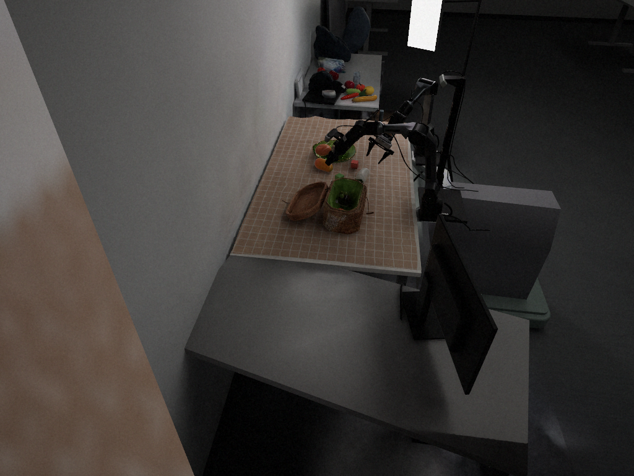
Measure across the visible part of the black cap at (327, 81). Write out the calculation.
Actual span: about 23.8 cm
Endpoints: (309, 79), (341, 83)
Apparent span = sqrt((341 - 309)^2 + (83 - 79)^2) = 32 px
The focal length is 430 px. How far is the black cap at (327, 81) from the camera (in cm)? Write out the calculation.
Distance from the camera = focal length * actual span / apparent span = 430 * 23.8 / 32 = 319.8 cm
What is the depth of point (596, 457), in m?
1.908
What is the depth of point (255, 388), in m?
2.142
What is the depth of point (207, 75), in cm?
142.1
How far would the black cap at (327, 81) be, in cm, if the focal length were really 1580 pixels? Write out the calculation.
Distance from the camera = focal length * actual span / apparent span = 1580 * 23.8 / 32 = 1175.1 cm
